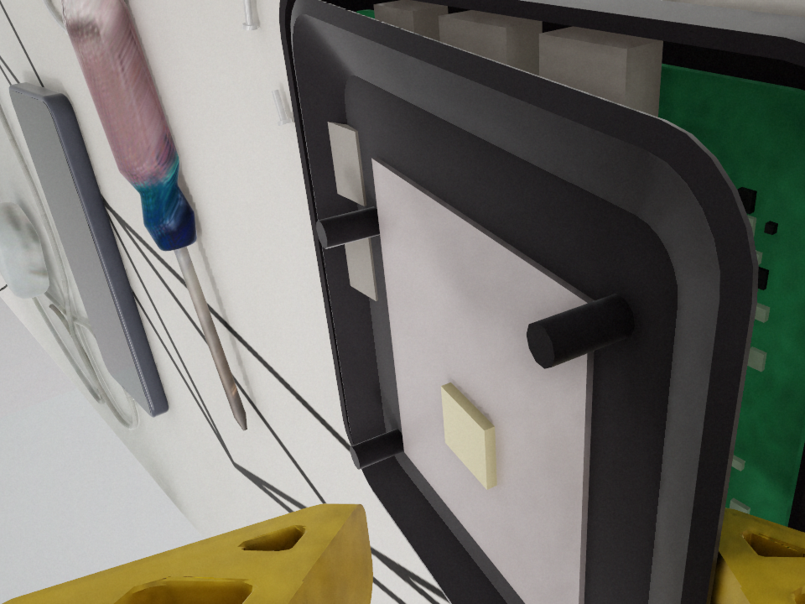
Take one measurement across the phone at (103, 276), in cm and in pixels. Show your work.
Real size ≈ 16.1 cm
Endpoints: (35, 84), (153, 417)
Size in the image = √((153 - 35)² + (417 - 84)²) = 353 px
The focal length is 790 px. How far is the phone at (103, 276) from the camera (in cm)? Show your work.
Distance from the camera = focal length · real size / size in the image = 790 · 16.1 / 353 = 36.0 cm
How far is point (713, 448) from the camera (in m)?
0.07
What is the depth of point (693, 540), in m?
0.08
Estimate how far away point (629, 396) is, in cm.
8.9
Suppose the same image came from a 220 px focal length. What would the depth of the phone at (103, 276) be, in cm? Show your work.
Distance from the camera = focal length · real size / size in the image = 220 · 16.1 / 353 = 10.0 cm
